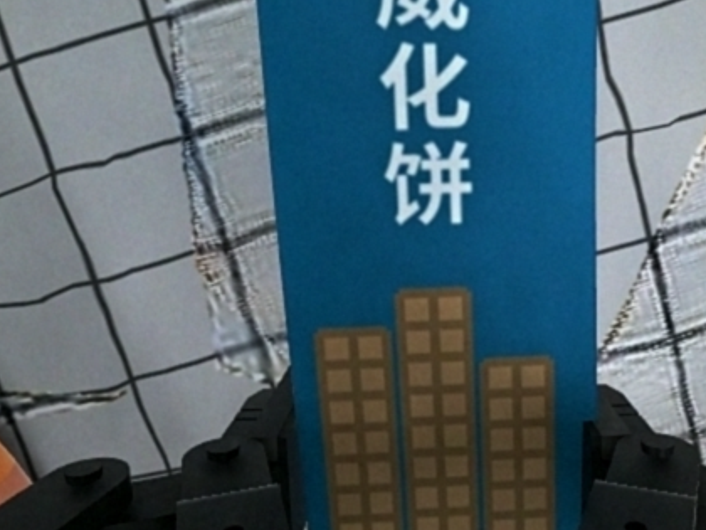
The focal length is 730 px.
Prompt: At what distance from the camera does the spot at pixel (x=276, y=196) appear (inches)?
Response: That's 4.5 inches.

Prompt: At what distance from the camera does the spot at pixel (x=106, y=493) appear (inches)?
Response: That's 4.2 inches.

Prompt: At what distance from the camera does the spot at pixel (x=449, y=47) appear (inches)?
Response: That's 4.3 inches.

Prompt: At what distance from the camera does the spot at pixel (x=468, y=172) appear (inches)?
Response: That's 4.4 inches.

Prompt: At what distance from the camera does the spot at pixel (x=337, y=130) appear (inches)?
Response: That's 4.4 inches.

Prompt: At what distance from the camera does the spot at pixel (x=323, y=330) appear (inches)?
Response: That's 4.7 inches.

